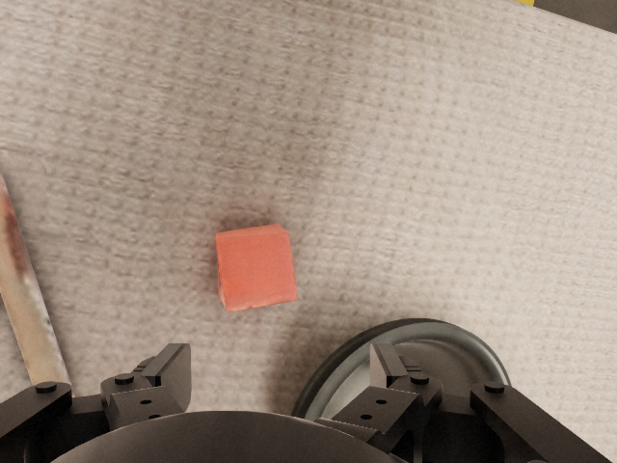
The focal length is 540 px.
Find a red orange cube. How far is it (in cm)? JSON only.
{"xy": [263, 271], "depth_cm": 26.3}
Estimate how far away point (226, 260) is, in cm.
25.8
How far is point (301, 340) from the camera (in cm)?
31.0
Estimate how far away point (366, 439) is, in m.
0.10
